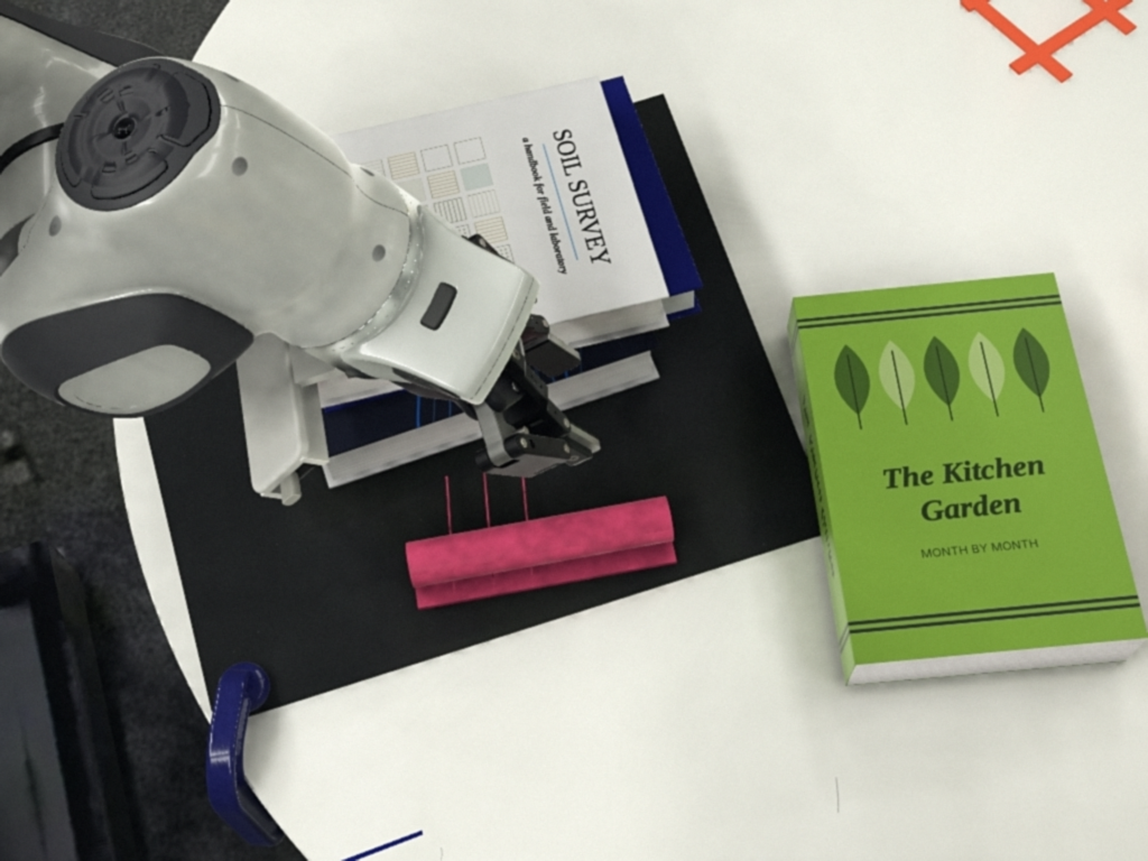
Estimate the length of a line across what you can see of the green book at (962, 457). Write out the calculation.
Actual span ≈ 26.0 cm
Edges: (934, 283), (998, 672)
Span in the image = √((998 - 934)² + (672 - 283)²) = 394 px
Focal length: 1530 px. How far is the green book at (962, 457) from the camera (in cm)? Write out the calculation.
Distance = focal length · actual span / span in the image = 1530 · 26.0 / 394 = 101.0 cm
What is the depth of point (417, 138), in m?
1.00
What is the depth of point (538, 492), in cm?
101.3
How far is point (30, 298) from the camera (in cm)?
64.4
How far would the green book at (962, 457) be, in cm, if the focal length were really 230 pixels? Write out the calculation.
Distance = focal length · actual span / span in the image = 230 · 26.0 / 394 = 15.2 cm
